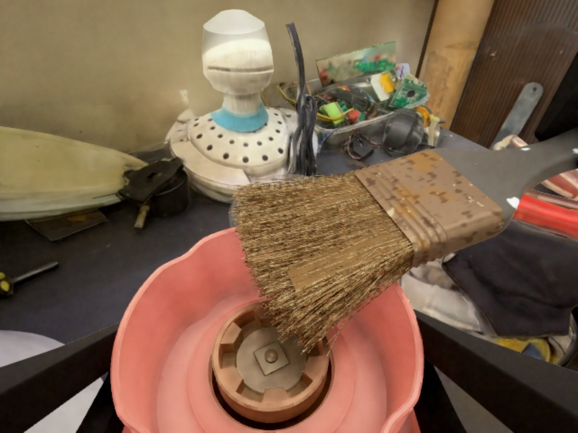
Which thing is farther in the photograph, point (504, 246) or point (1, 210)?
point (1, 210)

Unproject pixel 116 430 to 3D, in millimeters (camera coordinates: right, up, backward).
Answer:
(-48, -59, -102)

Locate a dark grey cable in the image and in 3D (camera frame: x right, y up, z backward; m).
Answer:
(294, 40), at (0.005, 0.144, -0.300)

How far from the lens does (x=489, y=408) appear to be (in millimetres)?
70

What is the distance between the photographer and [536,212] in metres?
0.338

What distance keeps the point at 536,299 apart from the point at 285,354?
0.185 meters

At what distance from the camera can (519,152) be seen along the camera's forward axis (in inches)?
5.12

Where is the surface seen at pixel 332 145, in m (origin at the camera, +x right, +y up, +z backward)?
(0.054, 0.087, -0.450)

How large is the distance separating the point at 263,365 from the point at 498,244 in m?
0.197

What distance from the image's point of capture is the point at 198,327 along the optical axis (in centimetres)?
13.8

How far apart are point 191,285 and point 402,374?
75 mm

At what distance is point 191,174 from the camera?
36.7 cm

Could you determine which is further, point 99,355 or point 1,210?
point 1,210

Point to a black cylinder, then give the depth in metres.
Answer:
(161,182), 0.346 metres

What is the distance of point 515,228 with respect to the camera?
10.06 inches

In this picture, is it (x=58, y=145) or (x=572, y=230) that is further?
(x=58, y=145)

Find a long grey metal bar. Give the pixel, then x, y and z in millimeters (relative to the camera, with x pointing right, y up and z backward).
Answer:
(518, 111), at (364, 167, -583)

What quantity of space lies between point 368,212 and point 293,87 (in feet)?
1.435

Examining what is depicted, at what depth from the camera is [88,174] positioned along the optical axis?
362 mm

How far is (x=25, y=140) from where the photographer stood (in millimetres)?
339

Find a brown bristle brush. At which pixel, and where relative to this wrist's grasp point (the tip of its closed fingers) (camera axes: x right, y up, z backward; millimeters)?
[328, 270], offset (16, 22, 23)
